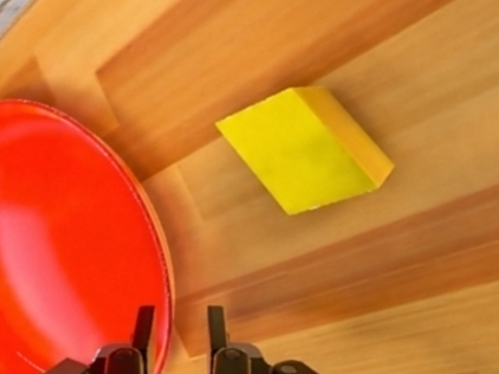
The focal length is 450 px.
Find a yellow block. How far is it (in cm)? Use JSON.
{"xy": [331, 161], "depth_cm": 13.2}
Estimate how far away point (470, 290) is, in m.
0.16
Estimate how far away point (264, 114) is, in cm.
14.0
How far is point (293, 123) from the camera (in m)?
0.14
